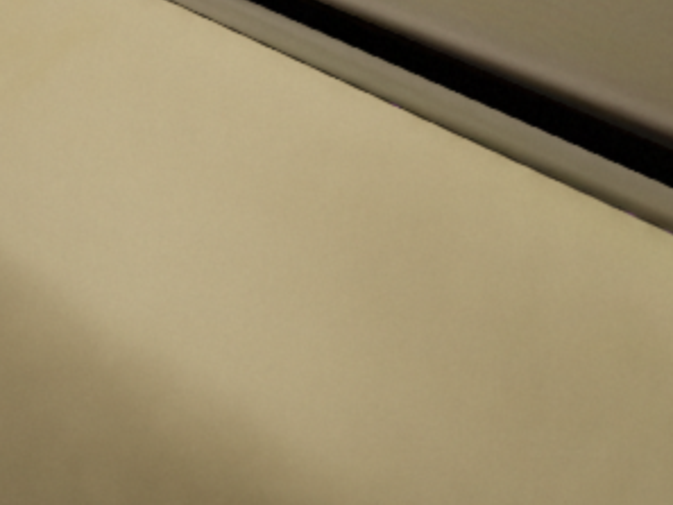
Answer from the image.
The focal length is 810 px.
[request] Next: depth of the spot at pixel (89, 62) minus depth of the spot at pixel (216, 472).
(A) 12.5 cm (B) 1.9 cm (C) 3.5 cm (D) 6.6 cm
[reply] C
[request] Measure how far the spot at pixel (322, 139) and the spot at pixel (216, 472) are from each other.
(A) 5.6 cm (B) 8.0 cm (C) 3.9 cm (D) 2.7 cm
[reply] B
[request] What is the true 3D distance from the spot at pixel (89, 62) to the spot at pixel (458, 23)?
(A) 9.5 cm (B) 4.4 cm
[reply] A
